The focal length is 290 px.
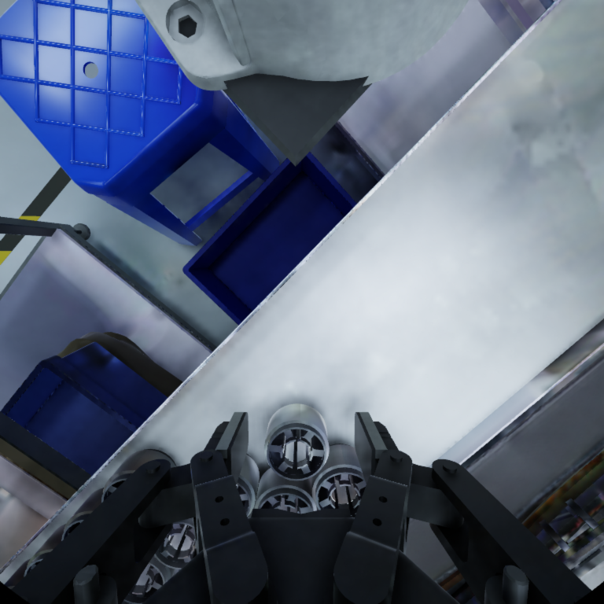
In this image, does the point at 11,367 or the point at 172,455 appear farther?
the point at 11,367

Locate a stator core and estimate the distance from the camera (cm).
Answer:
(303,467), 15.8 cm

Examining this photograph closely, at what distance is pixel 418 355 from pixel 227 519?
131mm

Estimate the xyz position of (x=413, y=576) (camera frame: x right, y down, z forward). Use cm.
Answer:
(2.7, 6.8, 7.2)

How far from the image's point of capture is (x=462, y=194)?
0.157 meters

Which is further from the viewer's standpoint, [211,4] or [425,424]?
[425,424]

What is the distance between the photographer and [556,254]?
16.3 cm

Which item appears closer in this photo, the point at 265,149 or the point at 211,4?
the point at 211,4

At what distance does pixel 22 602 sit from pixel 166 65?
629 mm

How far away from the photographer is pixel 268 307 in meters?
0.168

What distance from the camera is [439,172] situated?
155mm

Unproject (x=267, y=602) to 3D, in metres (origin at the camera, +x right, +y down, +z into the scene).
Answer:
(-0.008, 0.065, 0.063)

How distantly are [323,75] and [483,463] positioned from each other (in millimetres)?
220

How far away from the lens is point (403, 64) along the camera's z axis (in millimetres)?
135

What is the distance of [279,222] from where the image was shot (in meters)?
0.945

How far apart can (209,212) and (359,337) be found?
2.502 ft

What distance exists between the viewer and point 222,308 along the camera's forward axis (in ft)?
2.800

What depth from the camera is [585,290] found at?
16.7cm
